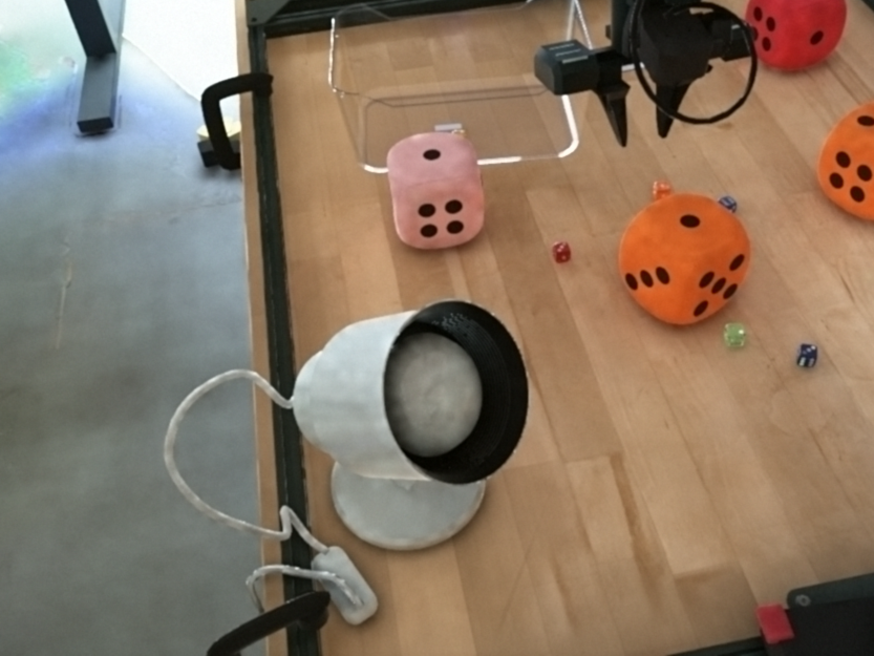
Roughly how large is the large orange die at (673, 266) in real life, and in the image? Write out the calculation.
True size ≈ 10.5 cm
Edge pixels: (638, 302), (729, 211)
Size in pixels = √((729 − 638)² + (302 − 211)²) = 129 px
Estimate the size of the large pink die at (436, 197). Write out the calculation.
True size ≈ 10.5 cm
Edge pixels: (428, 133), (444, 247)
Size in pixels = √((444 − 428)² + (247 − 133)²) = 115 px
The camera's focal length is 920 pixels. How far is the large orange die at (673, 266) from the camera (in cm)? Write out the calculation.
Distance from the camera = focal length × true size / size in pixels = 920 × 10.5 / 129 = 74.9 cm
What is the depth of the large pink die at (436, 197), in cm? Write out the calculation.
Distance from the camera = focal length × true size / size in pixels = 920 × 10.5 / 115 = 84.0 cm
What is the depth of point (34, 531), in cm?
154.8
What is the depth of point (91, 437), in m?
1.677
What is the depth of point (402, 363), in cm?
55.7
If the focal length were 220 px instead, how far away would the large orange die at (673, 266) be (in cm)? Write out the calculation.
Distance from the camera = focal length × true size / size in pixels = 220 × 10.5 / 129 = 17.9 cm
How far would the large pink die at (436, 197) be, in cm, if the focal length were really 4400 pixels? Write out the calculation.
Distance from the camera = focal length × true size / size in pixels = 4400 × 10.5 / 115 = 401.7 cm
